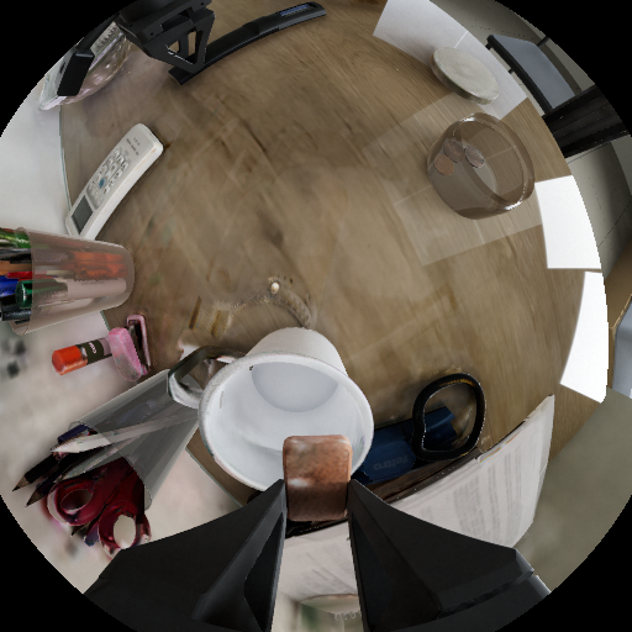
The clear pen cup @ (63, 275) is at a depth of 102 millimetres.
The z-distance from the camera to the white mug @ (282, 367) is 194 millimetres.
Looking through the camera, the red scissors @ (114, 478) are about 96 millimetres away.
The distance from the camera to the clear coin jar @ (505, 191) comes out to 171 millimetres.
